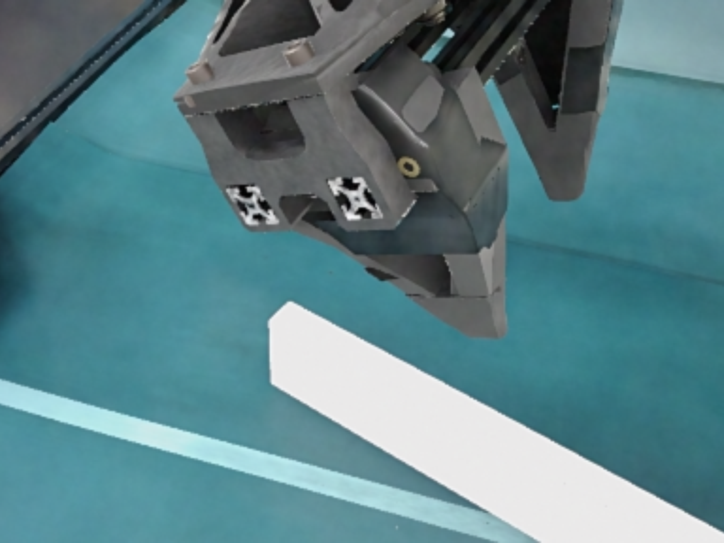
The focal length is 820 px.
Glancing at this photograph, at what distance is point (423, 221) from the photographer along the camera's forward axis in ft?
0.58

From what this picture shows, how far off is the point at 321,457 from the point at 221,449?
4.4 cm

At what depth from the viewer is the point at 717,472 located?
1.194 feet

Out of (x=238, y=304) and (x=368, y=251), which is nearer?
(x=368, y=251)

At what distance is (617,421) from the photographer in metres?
0.38

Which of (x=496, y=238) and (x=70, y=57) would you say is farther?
(x=70, y=57)

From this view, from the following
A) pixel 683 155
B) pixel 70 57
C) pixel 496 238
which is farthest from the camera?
pixel 70 57

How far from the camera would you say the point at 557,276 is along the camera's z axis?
0.46m

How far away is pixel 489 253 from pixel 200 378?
0.759 ft

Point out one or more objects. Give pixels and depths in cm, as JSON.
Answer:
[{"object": "white board", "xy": [560, 511], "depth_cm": 31.6}]

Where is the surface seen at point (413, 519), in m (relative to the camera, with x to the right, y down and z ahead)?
(0.022, 0.104, 0.341)

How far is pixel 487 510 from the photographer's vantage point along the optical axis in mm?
344

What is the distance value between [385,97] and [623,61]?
0.52 meters

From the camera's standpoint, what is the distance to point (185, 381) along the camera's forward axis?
0.39 meters

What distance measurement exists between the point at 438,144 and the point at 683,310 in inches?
12.88

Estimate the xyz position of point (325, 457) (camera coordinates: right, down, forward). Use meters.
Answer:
(-0.016, 0.082, 0.362)

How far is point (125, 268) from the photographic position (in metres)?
0.45

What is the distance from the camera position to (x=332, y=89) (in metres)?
0.15
